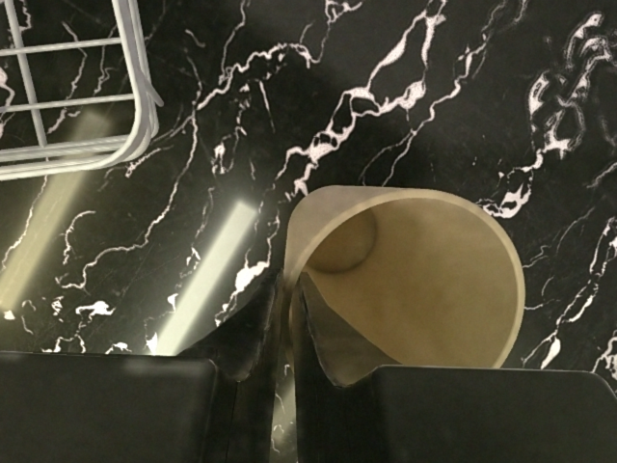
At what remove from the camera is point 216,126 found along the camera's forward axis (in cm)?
25.3

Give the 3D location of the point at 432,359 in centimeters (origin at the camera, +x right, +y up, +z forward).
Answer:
(5.3, -5.4, 17.0)

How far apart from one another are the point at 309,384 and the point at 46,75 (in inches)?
9.81

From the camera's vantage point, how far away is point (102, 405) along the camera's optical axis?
0.097 feet

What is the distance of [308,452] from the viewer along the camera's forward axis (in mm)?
90

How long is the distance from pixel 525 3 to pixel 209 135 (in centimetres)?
22.4

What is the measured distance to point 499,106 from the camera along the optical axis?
0.272 m

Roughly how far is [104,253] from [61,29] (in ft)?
0.443

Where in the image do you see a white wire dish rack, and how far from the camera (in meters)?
[145,94], 0.142 meters

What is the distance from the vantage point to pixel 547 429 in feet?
0.100

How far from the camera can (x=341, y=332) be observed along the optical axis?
0.294 feet

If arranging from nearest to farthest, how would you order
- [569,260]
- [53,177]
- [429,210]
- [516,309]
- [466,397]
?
1. [466,397]
2. [516,309]
3. [429,210]
4. [53,177]
5. [569,260]

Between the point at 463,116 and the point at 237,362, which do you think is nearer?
the point at 237,362

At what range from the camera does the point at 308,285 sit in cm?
12.7

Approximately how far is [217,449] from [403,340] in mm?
164

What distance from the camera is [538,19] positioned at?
0.265m

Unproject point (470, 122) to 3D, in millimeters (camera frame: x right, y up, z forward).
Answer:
(111, 74, 272)

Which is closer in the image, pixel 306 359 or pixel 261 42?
pixel 306 359
